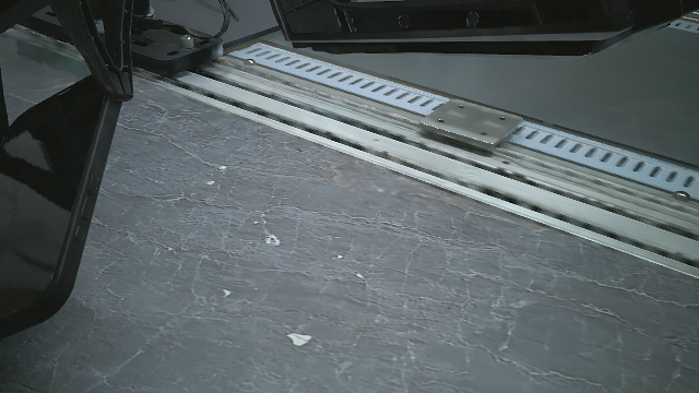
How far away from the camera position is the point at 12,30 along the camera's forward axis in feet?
2.314

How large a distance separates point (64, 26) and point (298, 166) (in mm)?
190

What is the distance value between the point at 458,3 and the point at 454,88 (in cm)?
45.2

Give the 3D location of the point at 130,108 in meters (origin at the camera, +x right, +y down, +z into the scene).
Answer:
(-0.162, -0.065, 0.574)

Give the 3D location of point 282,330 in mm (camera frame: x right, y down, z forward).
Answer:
(-31, 62, 363)

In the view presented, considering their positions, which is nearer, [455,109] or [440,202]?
[440,202]

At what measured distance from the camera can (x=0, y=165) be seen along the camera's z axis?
1.258 ft

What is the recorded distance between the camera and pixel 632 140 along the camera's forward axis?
554mm

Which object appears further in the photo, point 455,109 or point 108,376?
point 455,109

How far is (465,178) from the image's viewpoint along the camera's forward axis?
1.645 feet

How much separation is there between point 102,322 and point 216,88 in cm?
28.8

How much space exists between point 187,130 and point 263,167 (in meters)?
0.077

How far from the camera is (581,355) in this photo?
0.359 m

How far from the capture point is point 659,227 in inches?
18.59

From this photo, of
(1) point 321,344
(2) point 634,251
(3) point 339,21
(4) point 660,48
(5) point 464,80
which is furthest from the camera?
(4) point 660,48

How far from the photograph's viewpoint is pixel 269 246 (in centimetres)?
42.4

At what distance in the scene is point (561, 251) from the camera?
0.436 m
